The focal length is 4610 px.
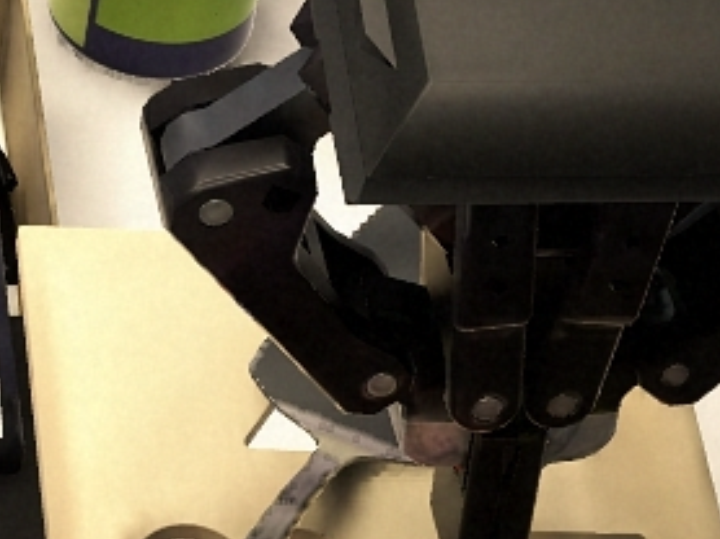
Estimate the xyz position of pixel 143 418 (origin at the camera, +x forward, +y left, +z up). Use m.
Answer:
(0.842, 0.039, -0.027)

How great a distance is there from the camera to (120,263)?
872 millimetres

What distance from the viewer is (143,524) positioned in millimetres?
822

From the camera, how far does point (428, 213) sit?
0.712 meters

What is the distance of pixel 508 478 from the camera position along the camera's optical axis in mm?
752

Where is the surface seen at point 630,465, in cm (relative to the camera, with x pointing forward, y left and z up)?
(85.3, -5.0, -3.6)

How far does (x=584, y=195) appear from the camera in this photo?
59.3 cm

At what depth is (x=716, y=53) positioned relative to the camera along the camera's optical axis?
1.938 feet

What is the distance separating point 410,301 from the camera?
29.12 inches

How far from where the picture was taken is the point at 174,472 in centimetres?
83.3

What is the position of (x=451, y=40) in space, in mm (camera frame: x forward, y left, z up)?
(584, -12, 29)

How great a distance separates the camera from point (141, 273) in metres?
0.871
